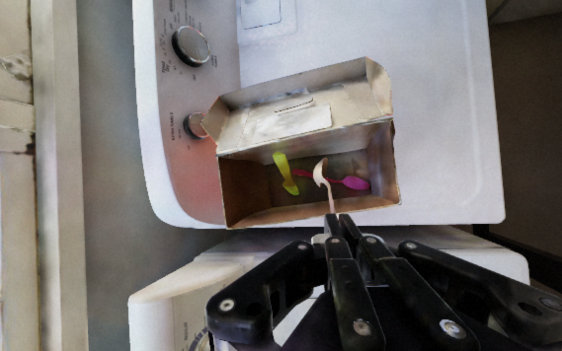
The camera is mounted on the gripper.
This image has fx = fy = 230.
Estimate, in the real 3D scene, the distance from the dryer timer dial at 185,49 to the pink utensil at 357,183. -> 16.1 inches
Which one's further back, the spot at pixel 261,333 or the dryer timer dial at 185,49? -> The dryer timer dial at 185,49
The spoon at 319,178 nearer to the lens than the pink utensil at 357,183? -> Yes
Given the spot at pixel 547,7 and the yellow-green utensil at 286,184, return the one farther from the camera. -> The spot at pixel 547,7
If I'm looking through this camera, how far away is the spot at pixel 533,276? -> 30.3 inches
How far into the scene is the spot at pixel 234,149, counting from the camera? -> 12.3 inches
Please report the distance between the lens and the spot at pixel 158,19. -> 16.4 inches
